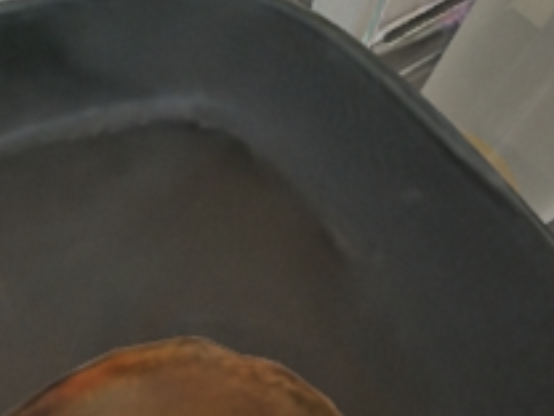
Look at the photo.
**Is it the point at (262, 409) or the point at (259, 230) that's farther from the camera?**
the point at (259, 230)

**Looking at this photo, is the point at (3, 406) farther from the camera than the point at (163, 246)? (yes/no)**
no

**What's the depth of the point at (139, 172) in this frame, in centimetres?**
17.8 cm

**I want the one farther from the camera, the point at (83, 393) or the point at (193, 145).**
the point at (193, 145)

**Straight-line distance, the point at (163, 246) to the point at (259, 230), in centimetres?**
3.0 cm

